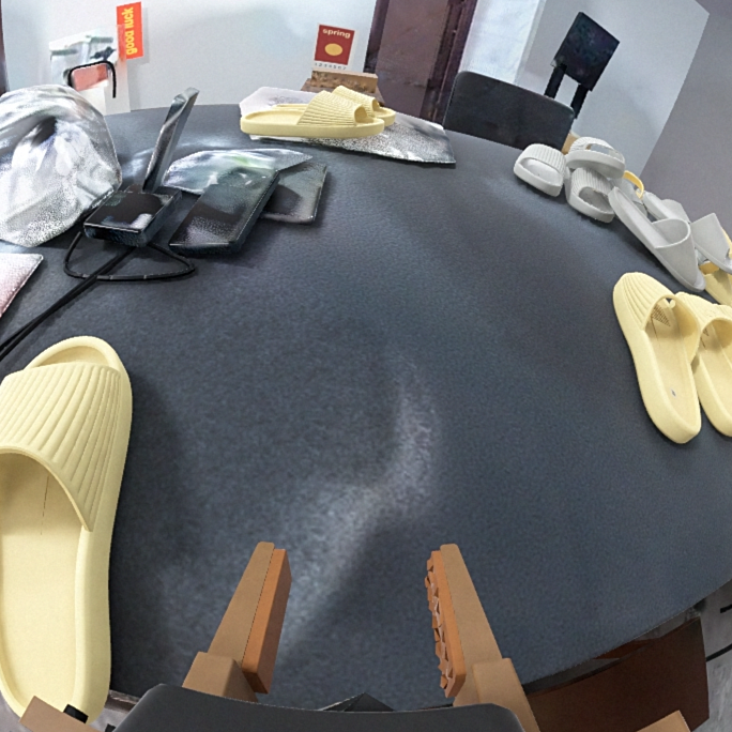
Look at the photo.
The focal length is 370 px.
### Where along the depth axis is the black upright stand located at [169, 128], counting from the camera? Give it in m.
Approx. 0.300 m.

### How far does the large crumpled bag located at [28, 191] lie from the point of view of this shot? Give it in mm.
Approx. 278 mm.

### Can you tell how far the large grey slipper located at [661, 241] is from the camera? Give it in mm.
Approx. 552 mm.

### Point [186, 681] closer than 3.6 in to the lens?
Yep.

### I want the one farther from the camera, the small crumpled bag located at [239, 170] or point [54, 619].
The small crumpled bag located at [239, 170].

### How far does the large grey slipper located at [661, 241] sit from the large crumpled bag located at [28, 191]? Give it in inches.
Approx. 40.6 in.

